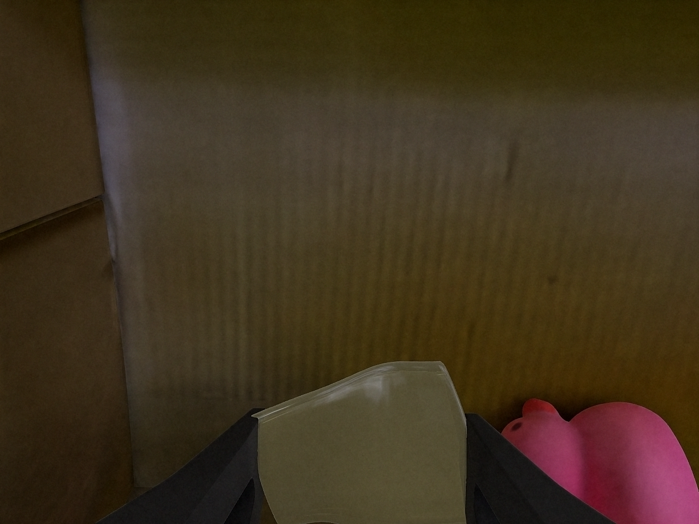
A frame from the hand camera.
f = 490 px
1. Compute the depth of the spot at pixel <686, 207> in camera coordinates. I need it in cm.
~13.1 cm
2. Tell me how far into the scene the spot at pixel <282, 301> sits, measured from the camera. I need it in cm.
~14.0 cm
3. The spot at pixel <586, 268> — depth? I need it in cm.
~13.7 cm
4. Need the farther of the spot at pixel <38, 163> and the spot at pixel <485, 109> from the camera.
the spot at pixel <485, 109>
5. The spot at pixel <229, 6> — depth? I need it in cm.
~11.5 cm
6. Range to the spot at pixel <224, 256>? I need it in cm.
~13.6 cm
